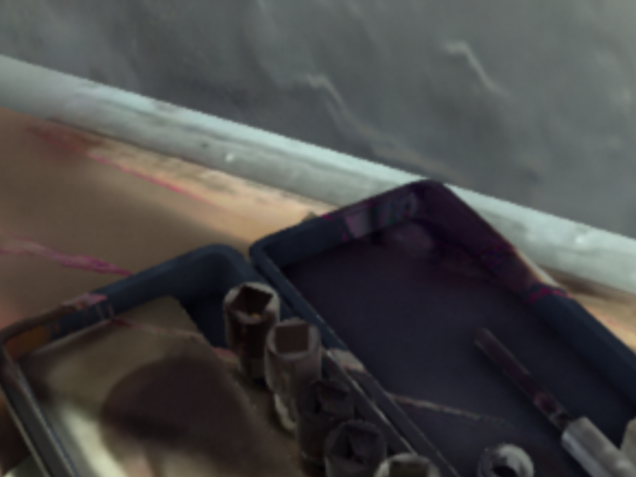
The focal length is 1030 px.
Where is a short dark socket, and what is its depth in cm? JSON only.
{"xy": [335, 405], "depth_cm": 37.3}
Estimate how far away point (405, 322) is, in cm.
43.0
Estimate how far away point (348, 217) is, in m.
0.460
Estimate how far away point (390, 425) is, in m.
0.377
